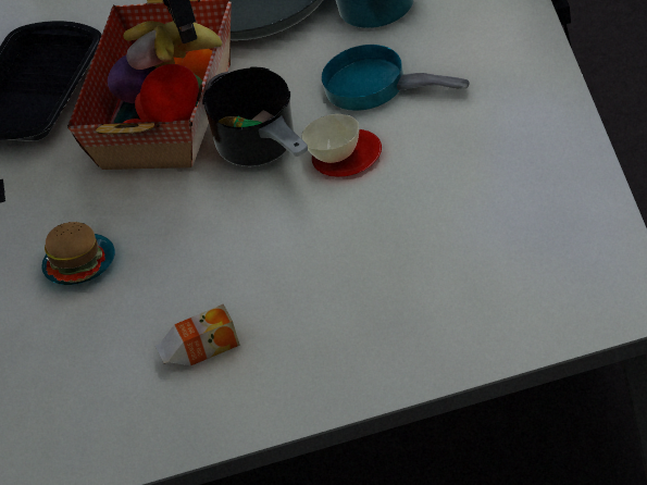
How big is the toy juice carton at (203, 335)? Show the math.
True span ≈ 10.2 cm
Edges: (159, 354), (233, 323)
Span in the image = √((233 − 159)² + (354 − 323)²) = 80 px
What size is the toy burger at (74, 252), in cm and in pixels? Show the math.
True span ≈ 8.0 cm
Edges: (72, 221), (76, 281)
Span in the image = √((76 − 72)² + (281 − 221)²) = 60 px
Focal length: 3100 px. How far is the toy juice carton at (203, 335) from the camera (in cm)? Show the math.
Depth = focal length × true span ÷ span in the image = 3100 × 10.2 ÷ 80 = 395.2 cm
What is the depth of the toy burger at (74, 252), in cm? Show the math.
Depth = focal length × true span ÷ span in the image = 3100 × 8.0 ÷ 60 = 413.3 cm
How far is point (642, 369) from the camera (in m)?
3.89
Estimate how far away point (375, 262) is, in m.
4.00
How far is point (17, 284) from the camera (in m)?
4.11
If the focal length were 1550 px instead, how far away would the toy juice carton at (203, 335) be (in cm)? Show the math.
Depth = focal length × true span ÷ span in the image = 1550 × 10.2 ÷ 80 = 197.6 cm
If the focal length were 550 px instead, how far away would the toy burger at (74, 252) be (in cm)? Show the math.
Depth = focal length × true span ÷ span in the image = 550 × 8.0 ÷ 60 = 73.3 cm
